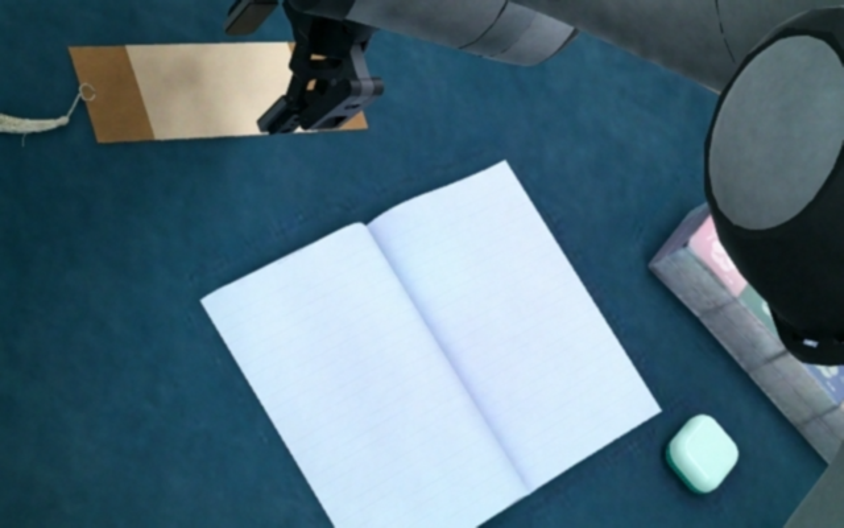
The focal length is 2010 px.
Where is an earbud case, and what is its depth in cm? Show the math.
Location: (700, 434)
Edges: (679, 431), (725, 477)
Apparent size = √((725 − 679)² + (477 − 431)²) = 65 px
True size ≈ 4.5 cm
Depth = focal length × true size / apparent size = 2010 × 4.5 / 65 = 139.2 cm
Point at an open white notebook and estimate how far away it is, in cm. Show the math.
Location: (468, 388)
Edges: (350, 224), (517, 501)
Apparent size = √((517 − 350)² + (501 − 224)²) = 323 px
True size ≈ 20.8 cm
Depth = focal length × true size / apparent size = 2010 × 20.8 / 323 = 129.4 cm
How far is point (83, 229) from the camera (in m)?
1.22
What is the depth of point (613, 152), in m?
1.50
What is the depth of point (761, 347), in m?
1.45
